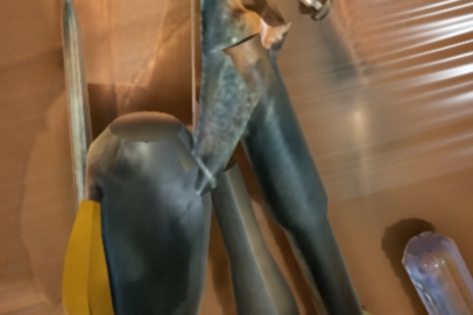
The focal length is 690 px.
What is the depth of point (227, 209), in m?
0.142
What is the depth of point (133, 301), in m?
0.133
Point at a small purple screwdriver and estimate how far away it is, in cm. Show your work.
Pixel: (435, 259)
Endpoints: (418, 291), (467, 267)
Span in pixels = sqrt((467 - 418)^2 + (291 - 267)^2) = 55 px
Actual span ≈ 1.2 cm
Depth = focal length * actual span / span in pixels = 690 * 1.2 / 55 = 15.1 cm
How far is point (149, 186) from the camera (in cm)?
12.4
